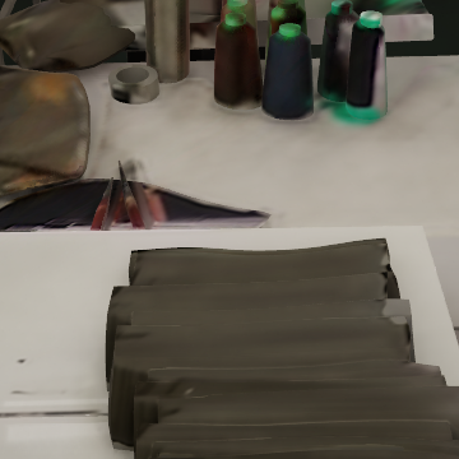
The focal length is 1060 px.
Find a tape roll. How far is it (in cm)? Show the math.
Position in the image: (130, 80)
Edges: (109, 88), (157, 80)
Span in the image = √((157 − 109)² + (88 − 80)²) = 49 px
True span ≈ 6.2 cm
Distance from the camera = focal length × true span / span in the image = 1060 × 6.2 / 49 = 134.1 cm
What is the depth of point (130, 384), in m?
0.743
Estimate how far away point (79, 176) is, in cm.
115.2
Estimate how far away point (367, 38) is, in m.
1.250
